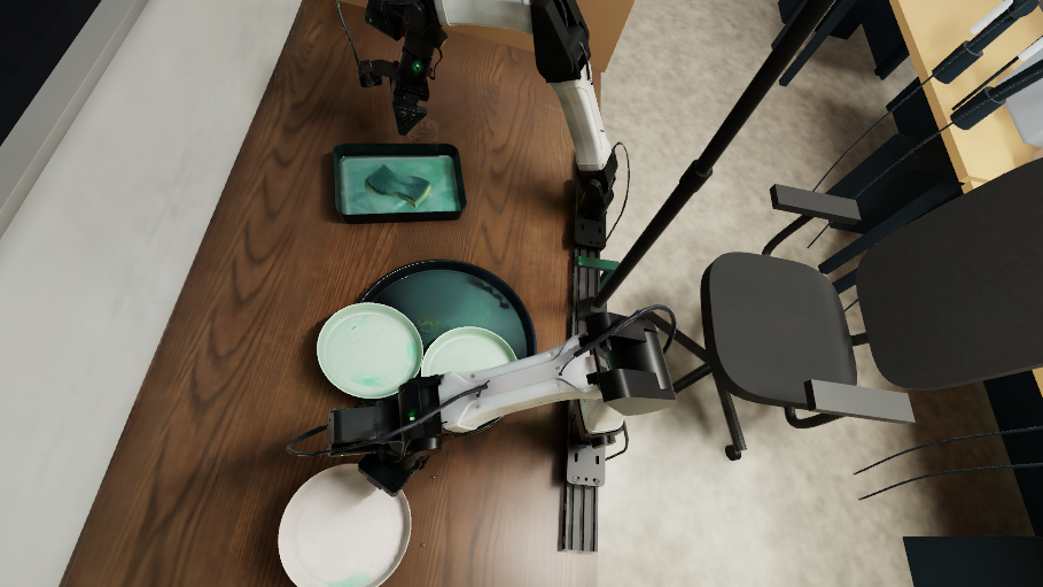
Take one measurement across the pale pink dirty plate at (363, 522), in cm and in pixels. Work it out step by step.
Physical size ≈ 18.5 cm
Edges: (288, 503), (396, 567)
Apparent size = √((396 - 288)² + (567 - 503)²) = 126 px
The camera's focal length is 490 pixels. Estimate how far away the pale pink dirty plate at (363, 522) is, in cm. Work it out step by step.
Depth = focal length × physical size / apparent size = 490 × 18.5 / 126 = 71.9 cm
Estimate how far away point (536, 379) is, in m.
0.504
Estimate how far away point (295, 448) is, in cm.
82.8
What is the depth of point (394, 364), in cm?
90.4
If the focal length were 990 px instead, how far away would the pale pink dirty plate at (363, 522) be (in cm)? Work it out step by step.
Depth = focal length × physical size / apparent size = 990 × 18.5 / 126 = 145.4 cm
